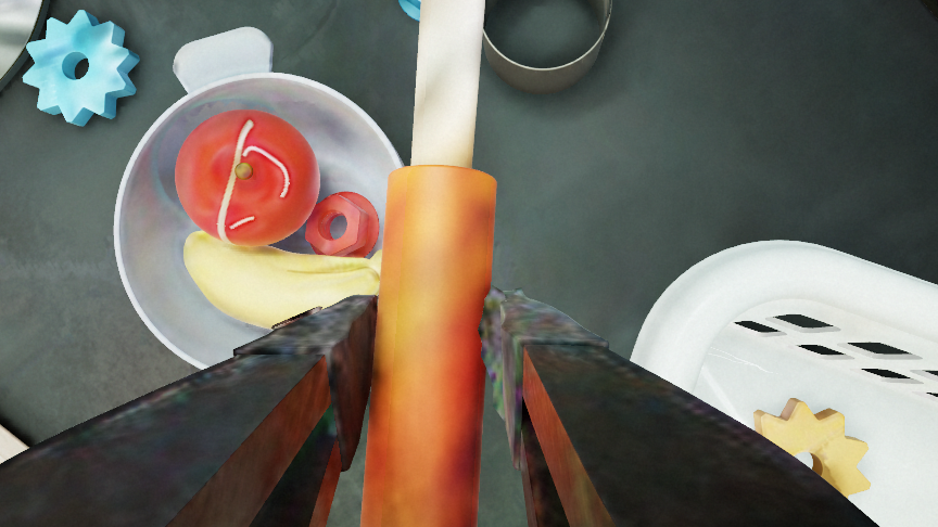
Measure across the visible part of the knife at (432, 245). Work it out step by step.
True size ≈ 1.9 cm
Opposite edges: (382, 243), (492, 249)
Size in the image = √((492 - 382)² + (249 - 243)²) = 110 px
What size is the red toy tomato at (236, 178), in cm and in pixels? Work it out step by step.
True size ≈ 5.5 cm
Opposite edges: (174, 178), (319, 178)
Size in the image = 319 - 174 = 145 px
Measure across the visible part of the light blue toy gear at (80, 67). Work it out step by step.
True size ≈ 5.6 cm
Opposite edges: (27, 44), (135, 92)
Size in the image = √((135 - 27)² + (92 - 44)²) = 118 px
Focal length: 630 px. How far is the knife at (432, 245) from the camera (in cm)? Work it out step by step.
Distance = focal length · true size / size in the image = 630 · 1.9 / 110 = 10.9 cm
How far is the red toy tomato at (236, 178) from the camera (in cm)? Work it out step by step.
Distance = focal length · true size / size in the image = 630 · 5.5 / 145 = 23.9 cm
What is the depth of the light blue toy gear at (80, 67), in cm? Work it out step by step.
Distance = focal length · true size / size in the image = 630 · 5.6 / 118 = 29.9 cm
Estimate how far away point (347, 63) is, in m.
0.298
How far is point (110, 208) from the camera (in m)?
0.304
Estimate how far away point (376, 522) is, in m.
0.099
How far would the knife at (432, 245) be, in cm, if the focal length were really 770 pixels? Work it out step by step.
Distance = focal length · true size / size in the image = 770 · 1.9 / 110 = 13.3 cm
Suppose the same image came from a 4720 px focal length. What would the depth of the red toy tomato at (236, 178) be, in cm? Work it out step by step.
Distance = focal length · true size / size in the image = 4720 · 5.5 / 145 = 179.0 cm
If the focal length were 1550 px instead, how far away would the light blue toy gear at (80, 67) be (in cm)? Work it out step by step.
Distance = focal length · true size / size in the image = 1550 · 5.6 / 118 = 73.6 cm
